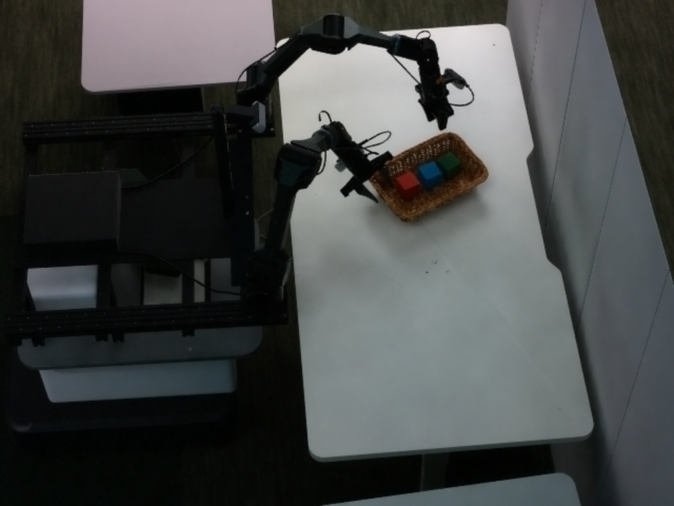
(1) distance from camera to the green cube seen at <445, 163>?
(A) 1.8 meters (B) 3.9 meters (C) 0.9 meters (D) 8.2 meters
Solution: B
(2) distance from camera to the surface at <266, 358>?
(A) 2.7 meters (B) 12.6 meters (C) 4.5 meters (D) 7.5 meters
Solution: C
(3) distance from camera to the red cube seen at <409, 185>?
(A) 3.8 meters (B) 2.0 meters
Solution: A
(4) distance from camera to the blue cube seen at <428, 173>?
(A) 0.8 meters (B) 3.8 meters (C) 8.3 meters (D) 1.8 meters
Solution: B
(5) distance from camera to the surface at <662, 387>?
(A) 2.9 meters (B) 4.6 meters
Solution: A
(6) distance from camera to the surface at <56, 364>?
(A) 8.1 meters (B) 0.9 meters (C) 1.9 meters (D) 3.9 meters
Solution: D
(7) Could you estimate how far the surface at <562, 218> is from the camera?
(A) 3.8 meters (B) 2.0 meters (C) 1.1 meters
Solution: A
(8) Work out how far the surface at <378, 71> is from the camera's viewpoint.
(A) 4.2 meters (B) 2.2 meters
Solution: A
